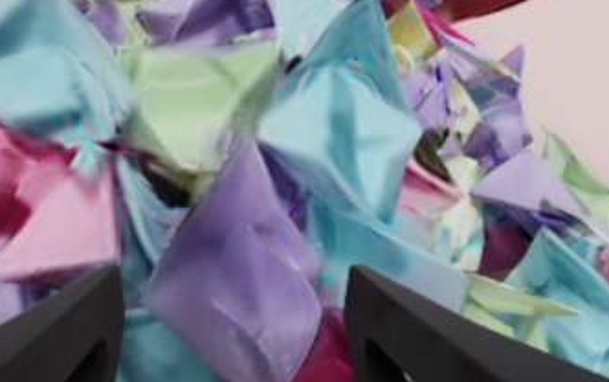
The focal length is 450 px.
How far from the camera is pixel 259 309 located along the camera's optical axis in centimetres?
9.9

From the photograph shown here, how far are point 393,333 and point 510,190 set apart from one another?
144mm

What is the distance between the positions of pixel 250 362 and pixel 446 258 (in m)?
0.075

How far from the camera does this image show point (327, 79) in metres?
0.134

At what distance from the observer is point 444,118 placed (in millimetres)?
174

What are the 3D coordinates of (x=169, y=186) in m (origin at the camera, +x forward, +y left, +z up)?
(0.134, 0.042, 0.001)

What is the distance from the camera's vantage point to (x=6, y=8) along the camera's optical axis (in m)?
0.092

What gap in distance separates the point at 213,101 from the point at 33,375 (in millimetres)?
92

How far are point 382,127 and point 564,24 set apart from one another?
23.2 cm

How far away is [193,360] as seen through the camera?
11.0 cm

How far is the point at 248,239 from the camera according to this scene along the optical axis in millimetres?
104

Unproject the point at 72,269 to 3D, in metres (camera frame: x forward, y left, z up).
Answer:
(0.108, 0.060, -0.020)

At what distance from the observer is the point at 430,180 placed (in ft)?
0.518

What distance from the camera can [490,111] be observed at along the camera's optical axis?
0.221 m

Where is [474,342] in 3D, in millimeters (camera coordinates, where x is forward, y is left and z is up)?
(57, -19, -18)

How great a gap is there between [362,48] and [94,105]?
0.237 feet

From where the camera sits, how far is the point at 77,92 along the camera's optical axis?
99mm
